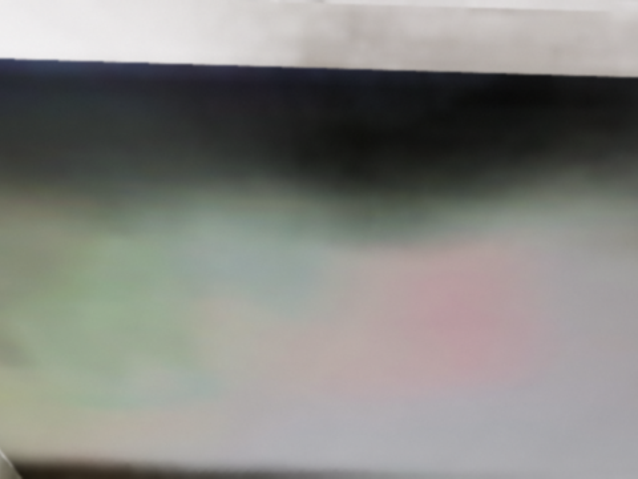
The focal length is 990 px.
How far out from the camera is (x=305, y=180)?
195 mm

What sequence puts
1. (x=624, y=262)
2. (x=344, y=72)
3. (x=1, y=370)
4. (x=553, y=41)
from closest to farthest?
(x=553, y=41)
(x=344, y=72)
(x=624, y=262)
(x=1, y=370)

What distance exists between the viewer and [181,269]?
0.228m

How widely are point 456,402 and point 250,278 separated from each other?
3.64 inches

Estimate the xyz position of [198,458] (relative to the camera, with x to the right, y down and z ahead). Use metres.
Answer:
(-0.042, 0.077, 0.348)

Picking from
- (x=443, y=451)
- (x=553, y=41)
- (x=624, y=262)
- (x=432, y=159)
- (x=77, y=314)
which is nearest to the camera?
(x=553, y=41)

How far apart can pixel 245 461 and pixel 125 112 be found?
19.8cm

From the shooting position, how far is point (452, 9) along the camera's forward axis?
131mm

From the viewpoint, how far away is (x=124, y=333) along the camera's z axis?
260mm

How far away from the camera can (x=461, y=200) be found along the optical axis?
19.9 cm

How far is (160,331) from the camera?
10.16 inches

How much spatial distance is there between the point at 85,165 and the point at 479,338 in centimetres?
11.3

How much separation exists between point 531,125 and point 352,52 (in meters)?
0.051

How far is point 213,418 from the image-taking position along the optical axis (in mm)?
312

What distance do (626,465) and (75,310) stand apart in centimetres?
19.6

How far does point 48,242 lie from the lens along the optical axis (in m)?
0.220

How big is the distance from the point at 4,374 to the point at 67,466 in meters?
0.086

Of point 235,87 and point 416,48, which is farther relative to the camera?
point 235,87

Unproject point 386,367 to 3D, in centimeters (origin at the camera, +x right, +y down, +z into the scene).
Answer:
(1.8, 3.5, 27.3)

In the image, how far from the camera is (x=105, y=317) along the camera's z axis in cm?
25.2

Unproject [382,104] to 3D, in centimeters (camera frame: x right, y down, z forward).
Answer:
(1.1, -2.4, 17.3)

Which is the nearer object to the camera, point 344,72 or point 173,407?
point 344,72

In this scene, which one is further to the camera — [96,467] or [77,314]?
[96,467]
